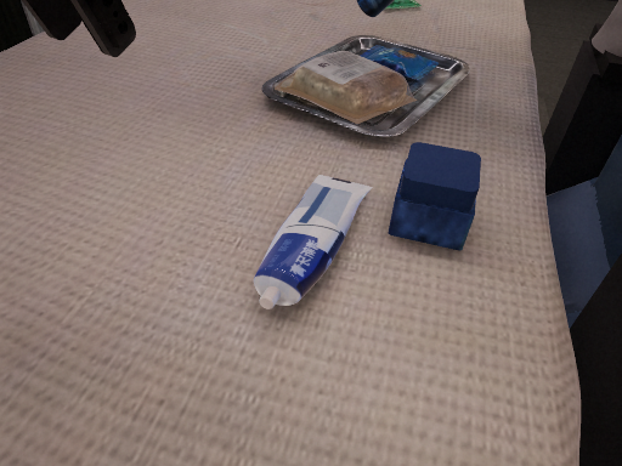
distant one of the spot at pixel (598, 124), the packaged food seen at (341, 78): the spot at pixel (598, 124)
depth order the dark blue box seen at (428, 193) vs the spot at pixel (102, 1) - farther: the dark blue box seen at (428, 193)
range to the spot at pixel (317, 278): 33.5 centimeters
